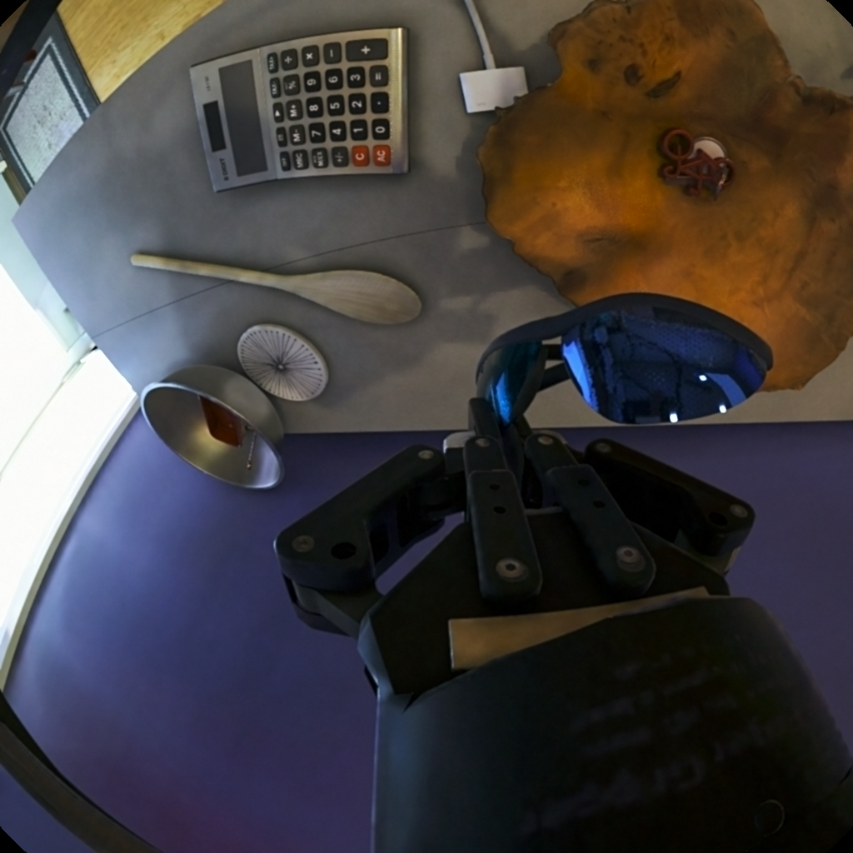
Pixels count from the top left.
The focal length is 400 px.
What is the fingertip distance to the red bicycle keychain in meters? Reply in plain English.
My estimate: 0.212 metres.
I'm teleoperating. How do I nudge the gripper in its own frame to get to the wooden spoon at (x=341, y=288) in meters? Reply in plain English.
0.093 metres left, 0.032 metres up and 0.177 metres forward from the fingertips.
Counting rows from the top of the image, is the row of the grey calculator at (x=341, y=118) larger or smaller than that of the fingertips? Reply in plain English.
The row number is smaller for the grey calculator at (x=341, y=118).
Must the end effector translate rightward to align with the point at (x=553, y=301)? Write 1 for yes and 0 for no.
1
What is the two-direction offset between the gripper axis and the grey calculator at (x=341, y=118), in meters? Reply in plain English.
The sideways and vertical offset from the gripper's axis to the grey calculator at (x=341, y=118) is 0.078 metres left and 0.155 metres up.
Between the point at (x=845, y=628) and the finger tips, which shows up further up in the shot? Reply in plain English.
The finger tips are further up in the shot.
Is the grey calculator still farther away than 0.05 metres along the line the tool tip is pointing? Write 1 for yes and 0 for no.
1
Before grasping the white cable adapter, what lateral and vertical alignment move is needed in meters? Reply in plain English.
That's 0.014 metres right and 0.172 metres up.
